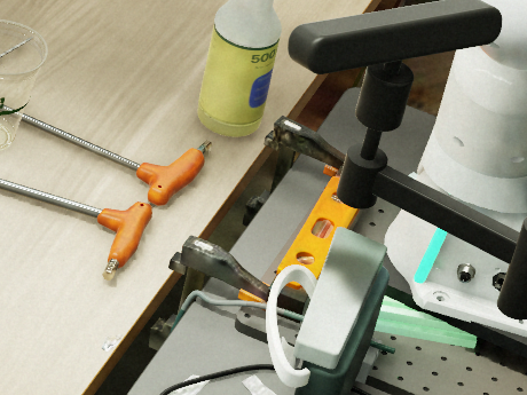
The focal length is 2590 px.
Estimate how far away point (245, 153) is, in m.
2.677
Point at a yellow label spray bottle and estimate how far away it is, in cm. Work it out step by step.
Position in the image: (228, 68)
Endpoints: (209, 44), (274, 57)
Span in pixels = √((274 - 209)² + (57 - 44)²) = 66 px
Real span ≈ 6.8 cm
Distance = focal length × real span / span in pixels = 2590 × 6.8 / 66 = 266.8 cm
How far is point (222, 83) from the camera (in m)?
2.651
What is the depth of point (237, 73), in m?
2.638
